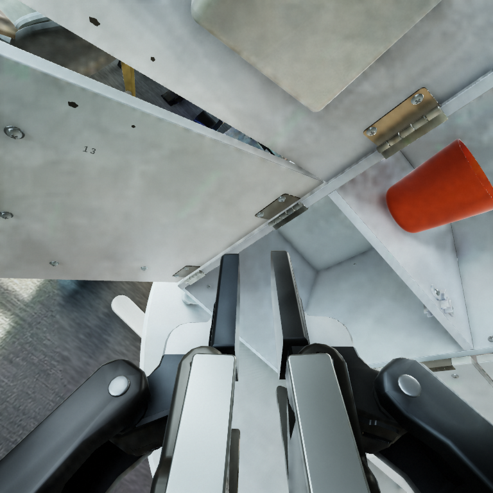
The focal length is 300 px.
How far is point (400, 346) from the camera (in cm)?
38.9
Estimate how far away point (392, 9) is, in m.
0.125
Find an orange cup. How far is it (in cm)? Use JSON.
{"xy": [439, 188], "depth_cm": 28.0}
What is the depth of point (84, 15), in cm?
14.9
